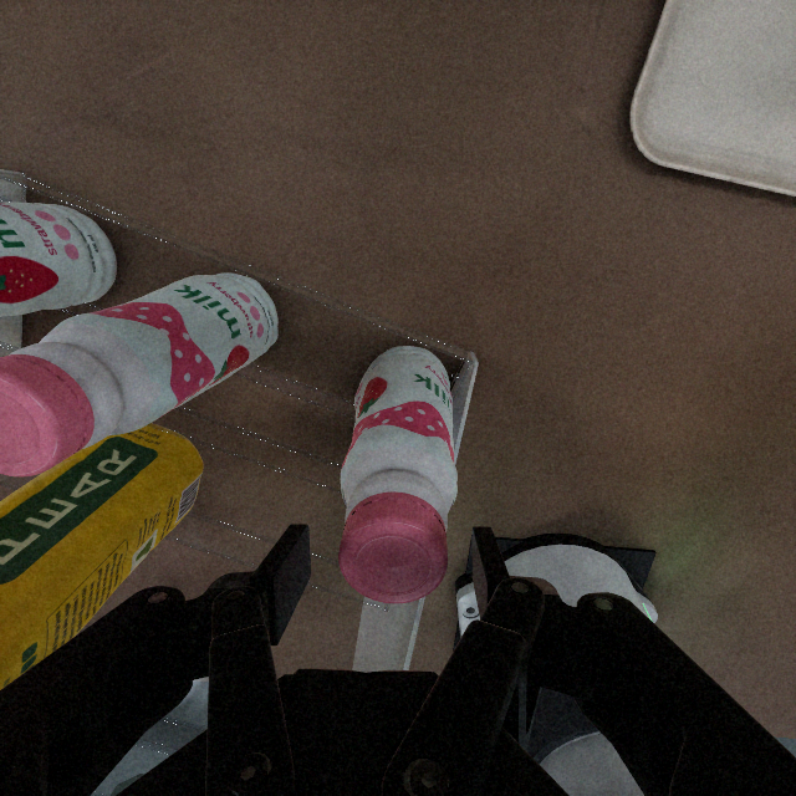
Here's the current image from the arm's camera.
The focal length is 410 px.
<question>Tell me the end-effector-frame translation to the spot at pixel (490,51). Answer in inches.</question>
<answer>right by 2.0, then up by 10.1, then forward by 5.2</answer>
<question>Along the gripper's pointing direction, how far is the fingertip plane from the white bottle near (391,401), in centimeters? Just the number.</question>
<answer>6.6</answer>
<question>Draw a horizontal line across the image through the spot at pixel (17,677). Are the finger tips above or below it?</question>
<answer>above</answer>
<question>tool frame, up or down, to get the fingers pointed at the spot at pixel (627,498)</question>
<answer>down</answer>
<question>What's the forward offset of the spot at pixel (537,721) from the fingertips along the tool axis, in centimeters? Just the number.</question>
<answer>9.8</answer>
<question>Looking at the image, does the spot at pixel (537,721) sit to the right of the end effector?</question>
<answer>yes</answer>
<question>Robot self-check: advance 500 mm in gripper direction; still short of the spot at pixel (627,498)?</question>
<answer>no</answer>
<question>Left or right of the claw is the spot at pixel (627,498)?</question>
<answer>right</answer>
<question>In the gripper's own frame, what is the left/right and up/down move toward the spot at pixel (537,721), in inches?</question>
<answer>right by 3.5, then down by 6.8</answer>
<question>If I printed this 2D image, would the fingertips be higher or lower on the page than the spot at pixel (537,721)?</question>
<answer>higher</answer>
